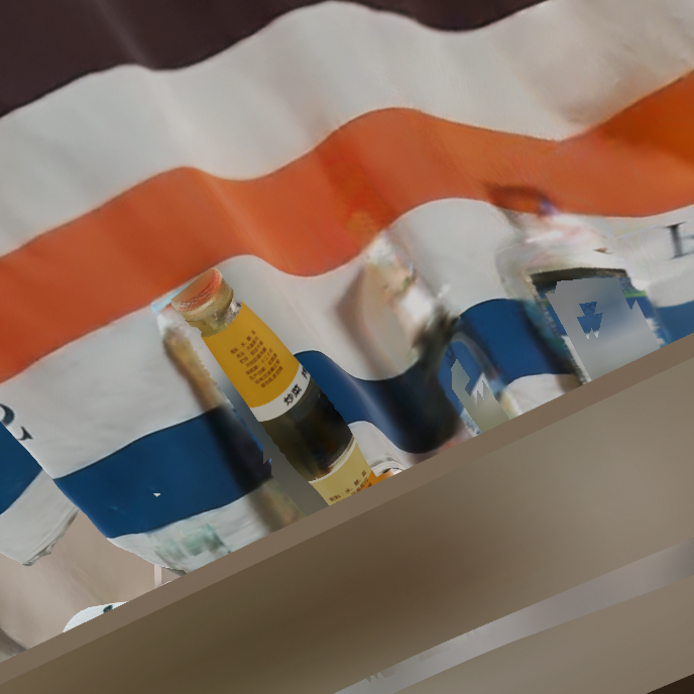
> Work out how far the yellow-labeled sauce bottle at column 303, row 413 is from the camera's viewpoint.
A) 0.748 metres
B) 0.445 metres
A)
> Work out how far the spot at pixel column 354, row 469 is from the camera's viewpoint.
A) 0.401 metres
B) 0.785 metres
B)
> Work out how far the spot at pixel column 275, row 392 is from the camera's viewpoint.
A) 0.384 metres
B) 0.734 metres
B)
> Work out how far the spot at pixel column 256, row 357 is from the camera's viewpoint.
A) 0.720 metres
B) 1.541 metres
A)
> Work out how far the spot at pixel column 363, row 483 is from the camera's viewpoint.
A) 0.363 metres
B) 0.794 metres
B)
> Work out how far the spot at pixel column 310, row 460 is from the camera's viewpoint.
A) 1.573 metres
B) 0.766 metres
B)
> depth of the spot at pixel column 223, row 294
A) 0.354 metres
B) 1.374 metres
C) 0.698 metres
C)
